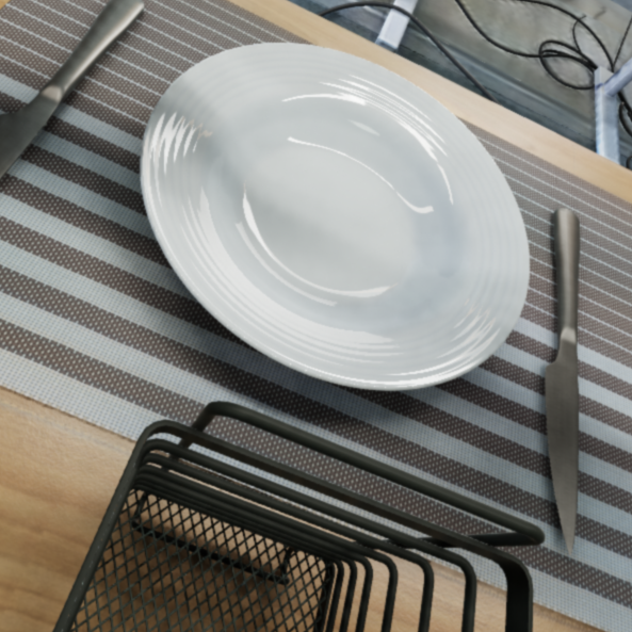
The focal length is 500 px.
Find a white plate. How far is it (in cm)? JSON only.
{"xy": [353, 231], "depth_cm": 28.4}
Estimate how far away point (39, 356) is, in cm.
21.4
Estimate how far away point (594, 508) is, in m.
0.259
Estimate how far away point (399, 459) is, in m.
0.240
